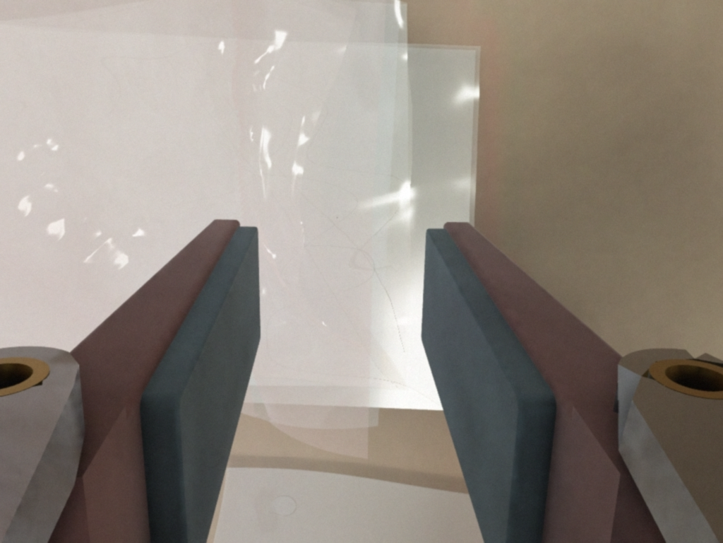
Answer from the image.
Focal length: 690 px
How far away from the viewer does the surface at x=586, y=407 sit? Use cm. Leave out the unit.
5.1
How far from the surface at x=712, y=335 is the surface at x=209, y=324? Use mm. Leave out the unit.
150
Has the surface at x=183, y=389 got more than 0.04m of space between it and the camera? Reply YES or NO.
YES
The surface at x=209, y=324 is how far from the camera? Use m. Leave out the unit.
0.069
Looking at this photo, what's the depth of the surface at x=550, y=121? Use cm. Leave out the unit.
16.8
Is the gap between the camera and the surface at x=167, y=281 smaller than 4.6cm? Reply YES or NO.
NO
